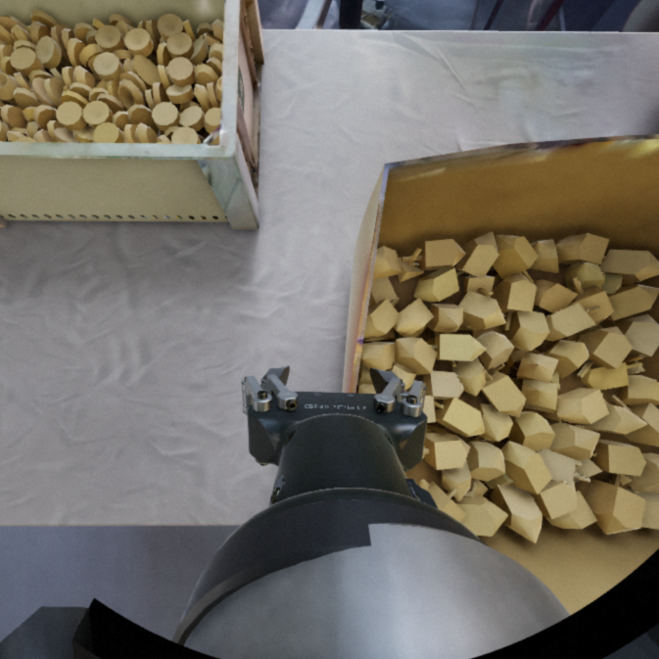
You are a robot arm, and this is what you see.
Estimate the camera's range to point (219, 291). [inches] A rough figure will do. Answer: Approximately 14 inches.
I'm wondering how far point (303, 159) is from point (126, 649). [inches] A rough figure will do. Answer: Approximately 20 inches.
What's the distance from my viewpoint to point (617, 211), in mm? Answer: Approximately 300 millimeters.
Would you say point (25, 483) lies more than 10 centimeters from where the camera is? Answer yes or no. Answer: Yes.
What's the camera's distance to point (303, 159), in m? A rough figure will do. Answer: Approximately 0.41 meters.
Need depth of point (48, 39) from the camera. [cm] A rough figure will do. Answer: Approximately 35 centimeters.
